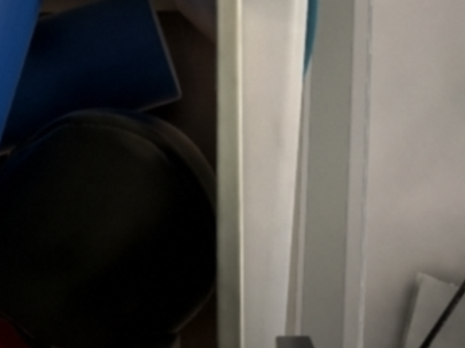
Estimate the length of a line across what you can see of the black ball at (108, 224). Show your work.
Physical size: about 5.1 cm
Edges: (16, 333), (186, 135)
Apparent size = sqrt((186 - 16)^2 + (333 - 135)^2) = 261 px
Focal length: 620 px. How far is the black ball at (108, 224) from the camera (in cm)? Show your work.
Depth = focal length * physical size / apparent size = 620 * 5.1 / 261 = 12.1 cm
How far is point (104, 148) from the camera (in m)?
0.121
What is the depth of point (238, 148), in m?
0.113
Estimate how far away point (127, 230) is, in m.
0.118
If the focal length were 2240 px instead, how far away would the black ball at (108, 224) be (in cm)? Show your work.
Depth = focal length * physical size / apparent size = 2240 * 5.1 / 261 = 43.8 cm
